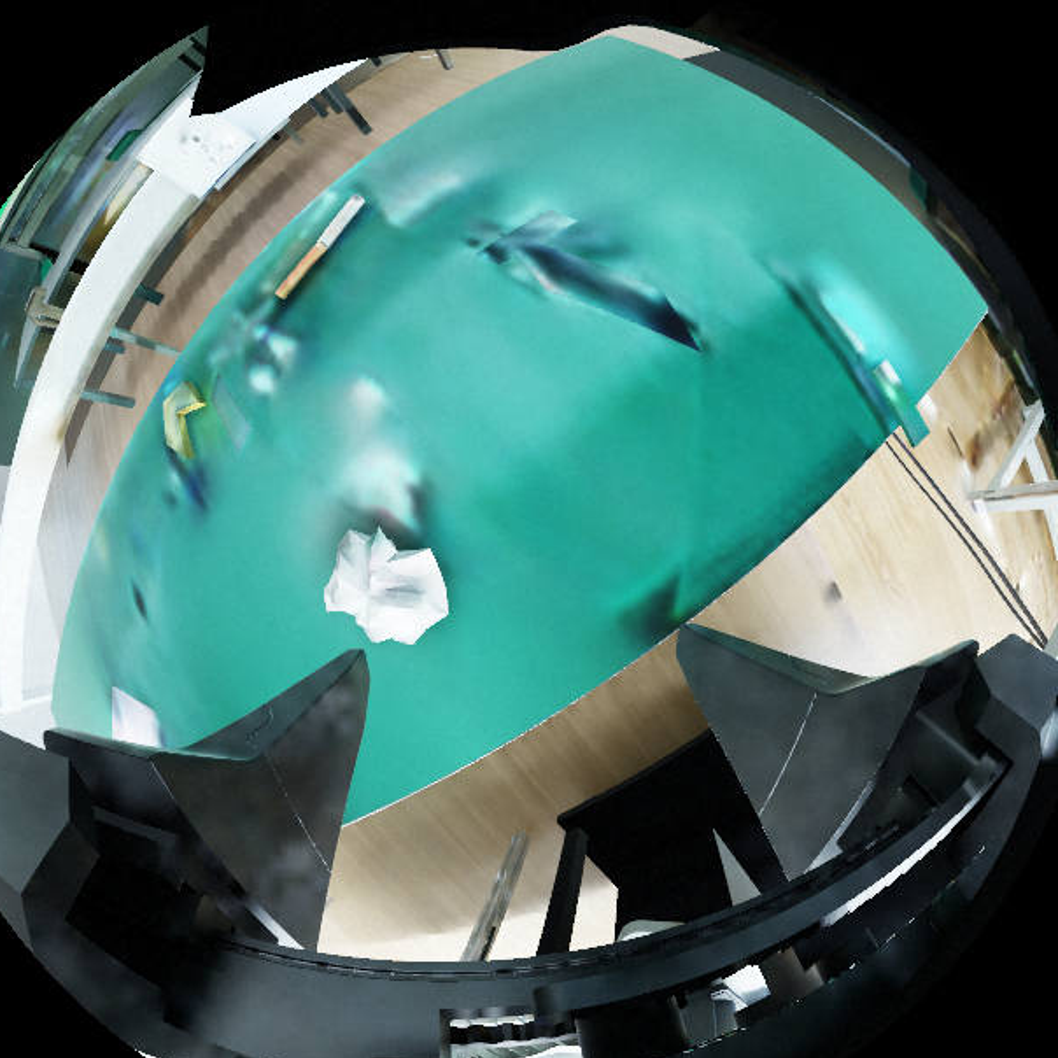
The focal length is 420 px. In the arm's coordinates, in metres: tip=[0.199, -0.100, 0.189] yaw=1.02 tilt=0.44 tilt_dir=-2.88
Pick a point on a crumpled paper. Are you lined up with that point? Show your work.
Crumpled paper: at (407, 592)
Spot straight below the gripper: (576, 590)
Error right in the picture ≈ -0.098 m
Error up in the picture ≈ 0.005 m
Picture right, in the arm's axes = (cos(yaw), sin(yaw)) = (cos(1.02), sin(1.02)) = (0.523, 0.852)
Picture up, in the arm's axes = (-sin(yaw), cos(yaw)) = (-0.852, 0.523)
Move = error right · picture right + error up · picture up = -0.098 · (0.523, 0.852) + 0.005 · (-0.852, 0.523) = (-0.056, -0.081) m
Goal = tip + move = (0.199, -0.100) + (-0.056, -0.081) = (0.143, -0.181) m
Distance to move = √((-0.056)² + (-0.081)²) = 0.098 m
Lined up (within 0.02 m)? 0.098 ≥ 0.02, so no
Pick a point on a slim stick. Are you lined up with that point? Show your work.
Slim stick: at (338, 221)
Spot straight below the gripper: (576, 590)
Error right in the picture ≈ -0.182 m
Error up in the picture ≈ 0.350 m
Picture right, in the arm's axes = (cos(yaw), sin(yaw)) = (cos(1.02), sin(1.02)) = (0.523, 0.852)
Picture up, in the arm's axes = (-sin(yaw), cos(yaw)) = (-0.852, 0.523)
Move = error right · picture right + error up · picture up = -0.182 · (0.523, 0.852) + 0.350 · (-0.852, 0.523) = (-0.393, 0.028) m
Goal = tip + move = (0.199, -0.100) + (-0.393, 0.028) = (-0.194, -0.072) m
Distance to move = √((-0.393)² + 0.028²) = 0.394 m
Lined up (within 0.02 m)? 0.394 ≥ 0.02, so no
